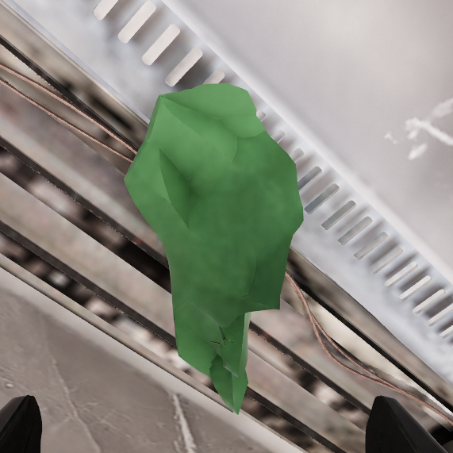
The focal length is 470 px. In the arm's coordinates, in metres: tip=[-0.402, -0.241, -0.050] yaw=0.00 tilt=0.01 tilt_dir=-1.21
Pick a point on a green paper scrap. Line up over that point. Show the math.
Green paper scrap: pixel (205, 168)
Going straight down, the gripper lands at: (207, 278)
Gap right in the image ≈ -0.002 m
Gap up in the image ≈ 0.025 m
Image right, in the arm's axes = (cos(yaw), sin(yaw)) = (cos(0.00), sin(0.00)) = (1.000, 0.000)
Image up, in the arm's axes = (-sin(yaw), cos(yaw)) = (0.000, 1.000)
Move = gap right × image right + gap up × image up = -0.002 × (1.000, 0.000) + 0.025 × (0.000, 1.000) = (-0.002, 0.025) m
New position = tip + move = (-0.402, -0.241) + (-0.002, 0.025) = (-0.404, -0.216) m
Distance to move = √((-0.002)² + 0.025²) = 0.025 m
Already lined up (within 0.02 m)? 0.025 ≥ 0.02, so no
